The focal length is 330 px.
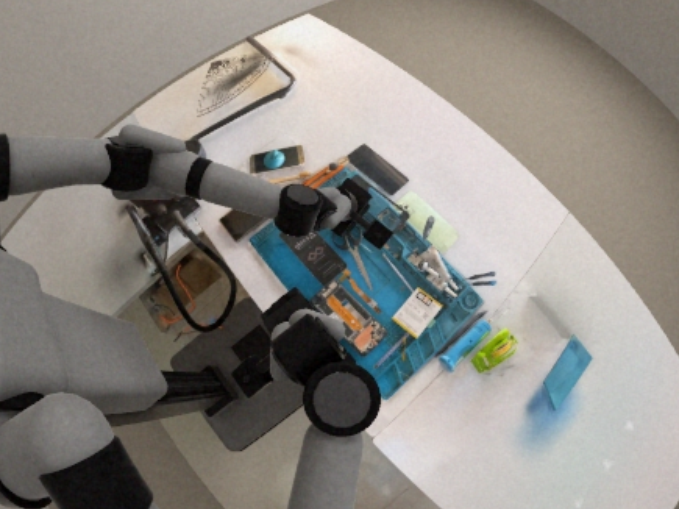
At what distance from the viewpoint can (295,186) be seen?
1.559ft

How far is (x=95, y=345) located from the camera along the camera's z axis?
0.391m

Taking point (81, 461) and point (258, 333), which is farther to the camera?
point (258, 333)

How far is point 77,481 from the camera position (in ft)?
0.456

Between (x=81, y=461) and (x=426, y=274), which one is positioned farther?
(x=426, y=274)

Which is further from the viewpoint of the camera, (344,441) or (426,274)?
(426,274)

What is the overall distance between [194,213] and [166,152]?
1.175ft

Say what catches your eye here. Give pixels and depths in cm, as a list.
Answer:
- green tape dispenser (481, 361): 59.6 cm
- light green phone back cover (448, 233): 72.4 cm
- black replacement screen (308, 252): 71.9 cm
- blue silicone mat (386, 292): 68.3 cm
- flat teal slab (572, 372): 58.7 cm

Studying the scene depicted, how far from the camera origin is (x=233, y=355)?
3.902 ft

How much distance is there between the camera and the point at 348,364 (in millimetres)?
257

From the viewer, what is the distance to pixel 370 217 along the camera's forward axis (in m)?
0.744

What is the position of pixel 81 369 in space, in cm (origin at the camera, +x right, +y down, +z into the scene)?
(-34.4, 15.2, 32.5)

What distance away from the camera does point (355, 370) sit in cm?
25.5

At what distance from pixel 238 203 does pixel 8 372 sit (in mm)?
369

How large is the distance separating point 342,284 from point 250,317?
2.217 ft

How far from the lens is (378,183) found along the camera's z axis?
0.774 meters

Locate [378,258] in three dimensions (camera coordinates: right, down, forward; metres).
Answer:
(0.085, 0.009, 0.710)

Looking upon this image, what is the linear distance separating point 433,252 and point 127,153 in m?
0.609
